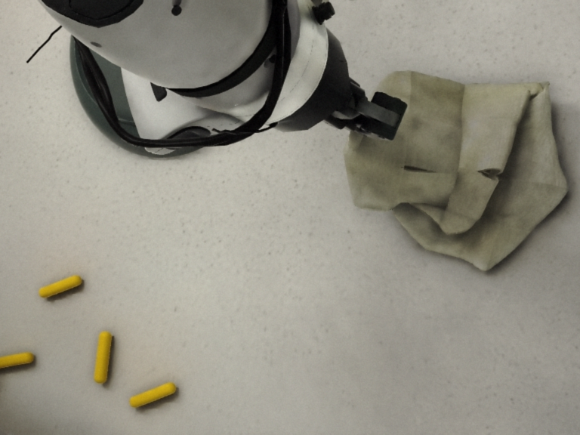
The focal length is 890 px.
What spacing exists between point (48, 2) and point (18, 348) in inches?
24.90

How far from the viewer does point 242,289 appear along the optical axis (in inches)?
32.99

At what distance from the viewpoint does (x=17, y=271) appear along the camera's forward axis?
96.1 cm

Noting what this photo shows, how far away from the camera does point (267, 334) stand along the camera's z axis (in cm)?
82.0

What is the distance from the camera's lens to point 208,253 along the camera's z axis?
33.84 inches

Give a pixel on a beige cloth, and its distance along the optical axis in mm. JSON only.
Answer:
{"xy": [477, 163], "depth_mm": 702}

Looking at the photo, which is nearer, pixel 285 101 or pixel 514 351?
pixel 285 101

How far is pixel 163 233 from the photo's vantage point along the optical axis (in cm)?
88.5

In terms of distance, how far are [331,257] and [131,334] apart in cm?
22.8

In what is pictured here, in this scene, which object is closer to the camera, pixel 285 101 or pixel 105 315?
pixel 285 101

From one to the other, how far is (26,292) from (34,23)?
0.300 m

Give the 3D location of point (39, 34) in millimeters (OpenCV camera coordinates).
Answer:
(-279, -204, 991)

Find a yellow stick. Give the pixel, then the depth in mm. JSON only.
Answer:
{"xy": [103, 345], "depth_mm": 884}

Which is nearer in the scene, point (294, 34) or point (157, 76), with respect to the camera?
point (157, 76)

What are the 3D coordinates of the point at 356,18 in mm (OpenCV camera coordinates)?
(61, -185, 822)

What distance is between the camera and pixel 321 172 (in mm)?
817

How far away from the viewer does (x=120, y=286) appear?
900 millimetres

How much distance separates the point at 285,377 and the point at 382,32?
0.327 m

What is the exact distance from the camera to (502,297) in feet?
2.396
